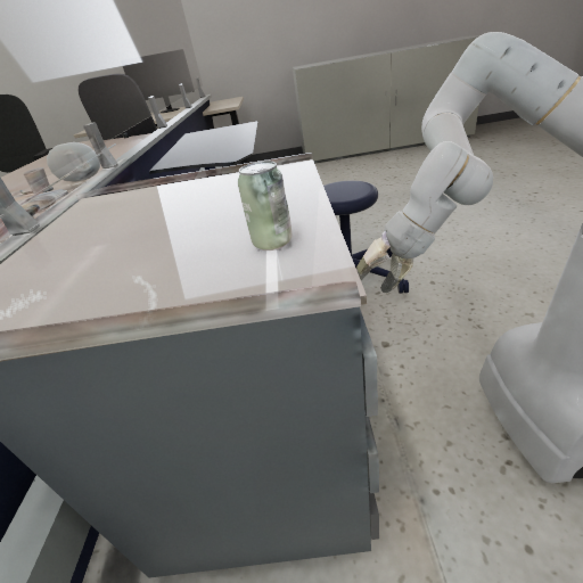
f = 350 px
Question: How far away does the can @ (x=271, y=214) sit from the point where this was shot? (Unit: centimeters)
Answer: Roughly 50.6 cm.

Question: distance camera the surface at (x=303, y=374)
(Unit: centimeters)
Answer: Roughly 49.3 cm.

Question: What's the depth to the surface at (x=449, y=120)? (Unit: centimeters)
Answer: Roughly 80.6 cm.

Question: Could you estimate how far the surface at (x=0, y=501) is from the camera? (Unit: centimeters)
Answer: Roughly 72.9 cm.

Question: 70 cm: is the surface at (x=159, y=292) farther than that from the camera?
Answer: Nope.

